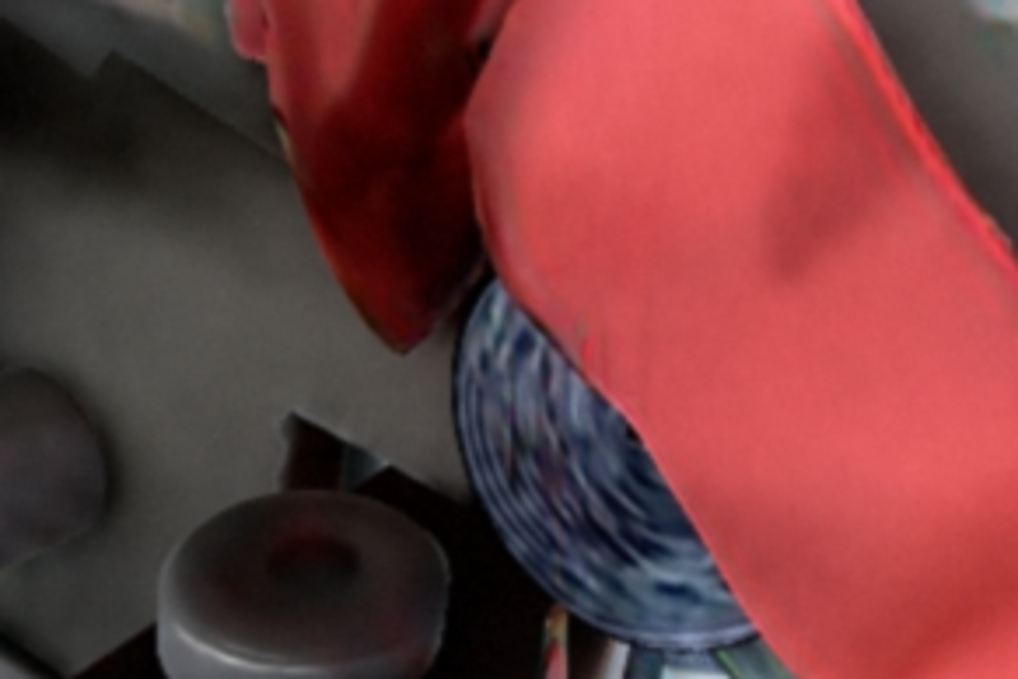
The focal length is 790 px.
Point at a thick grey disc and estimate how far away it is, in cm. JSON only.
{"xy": [260, 624], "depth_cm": 17.0}
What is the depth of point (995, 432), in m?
0.14
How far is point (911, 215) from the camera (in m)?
0.13
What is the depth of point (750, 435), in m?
0.15
